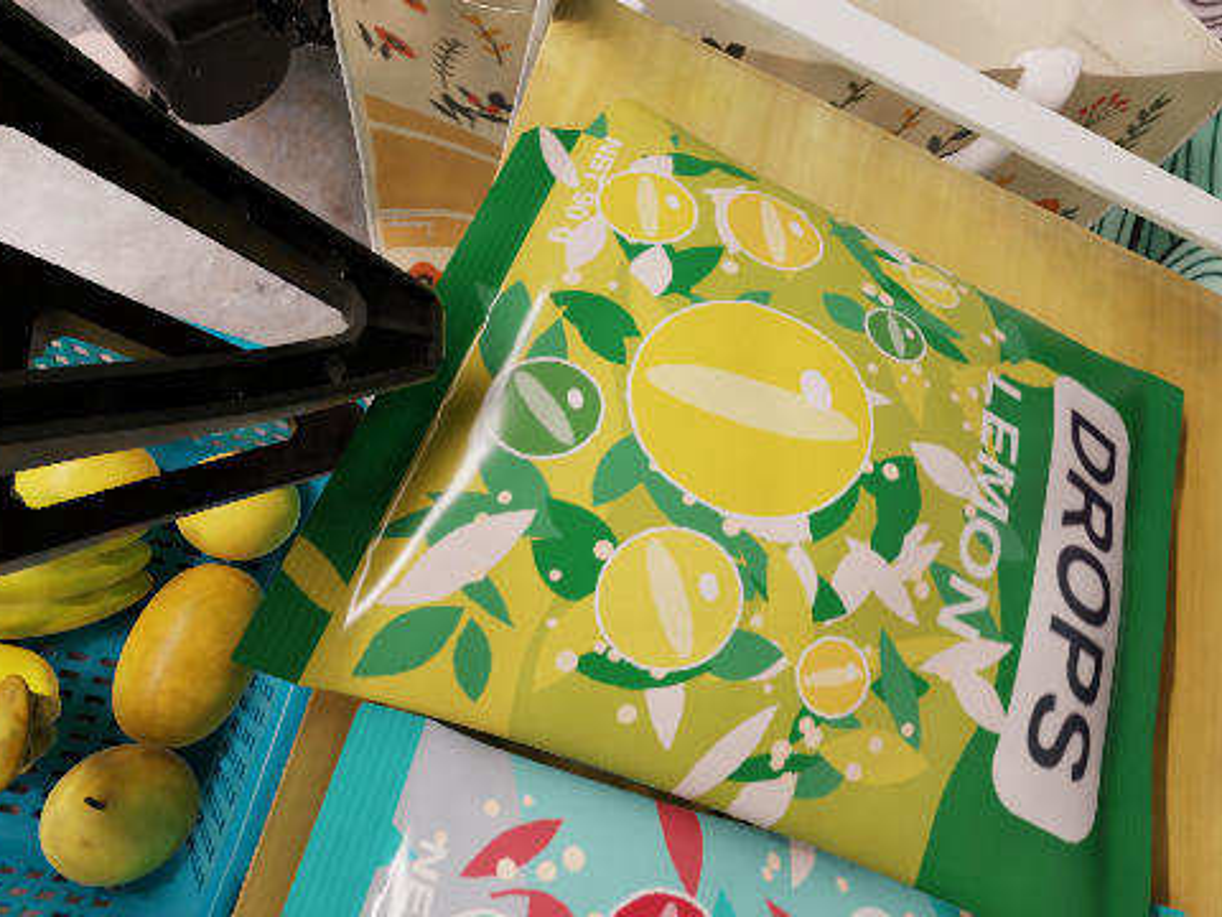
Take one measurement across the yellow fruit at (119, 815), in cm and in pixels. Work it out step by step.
Physical size ≈ 5.5 cm
Opposite edges: (73, 769), (165, 860)
Size in the image = √((165 - 73)² + (860 - 769)²) = 129 px
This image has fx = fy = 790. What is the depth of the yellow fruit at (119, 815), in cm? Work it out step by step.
Distance from the camera = focal length × physical size / size in the image = 790 × 5.5 / 129 = 33.7 cm
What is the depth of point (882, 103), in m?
0.277
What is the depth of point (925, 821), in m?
0.131
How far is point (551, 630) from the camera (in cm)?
12.1
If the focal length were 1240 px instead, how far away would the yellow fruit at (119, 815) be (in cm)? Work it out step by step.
Distance from the camera = focal length × physical size / size in the image = 1240 × 5.5 / 129 = 52.9 cm
